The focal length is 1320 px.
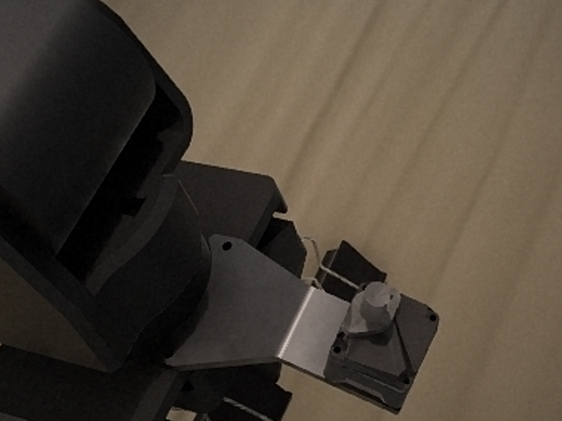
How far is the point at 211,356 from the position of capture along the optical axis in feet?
1.300

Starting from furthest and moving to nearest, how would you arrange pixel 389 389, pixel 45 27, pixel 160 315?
pixel 160 315, pixel 389 389, pixel 45 27

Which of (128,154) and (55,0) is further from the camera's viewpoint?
(128,154)

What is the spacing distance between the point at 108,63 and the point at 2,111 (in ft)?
0.111

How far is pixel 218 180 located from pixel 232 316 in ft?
0.192

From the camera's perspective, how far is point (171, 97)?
0.386 metres

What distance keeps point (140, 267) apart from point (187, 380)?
5.4cm

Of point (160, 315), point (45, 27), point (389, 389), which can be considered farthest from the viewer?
point (160, 315)

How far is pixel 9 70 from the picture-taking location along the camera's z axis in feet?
1.121

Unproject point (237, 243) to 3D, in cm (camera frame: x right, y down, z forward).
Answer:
(-1.4, 1.0, 41.9)

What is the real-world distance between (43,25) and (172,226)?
0.225 ft

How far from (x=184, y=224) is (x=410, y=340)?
7.3 cm

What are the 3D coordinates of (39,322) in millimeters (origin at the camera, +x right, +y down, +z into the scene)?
(-67, 31, 373)

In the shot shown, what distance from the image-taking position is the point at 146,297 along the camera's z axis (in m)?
0.382

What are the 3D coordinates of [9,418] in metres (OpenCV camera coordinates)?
(-0.083, 0.064, 0.414)

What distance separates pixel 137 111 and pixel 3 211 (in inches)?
1.96

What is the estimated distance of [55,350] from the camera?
0.387m

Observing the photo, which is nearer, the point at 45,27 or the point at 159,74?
the point at 45,27

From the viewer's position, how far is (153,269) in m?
0.378

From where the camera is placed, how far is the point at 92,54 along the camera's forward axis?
0.352 m

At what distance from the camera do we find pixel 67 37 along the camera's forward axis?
35.0 centimetres

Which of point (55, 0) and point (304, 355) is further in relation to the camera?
point (304, 355)

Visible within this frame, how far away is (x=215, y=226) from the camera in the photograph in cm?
43.1
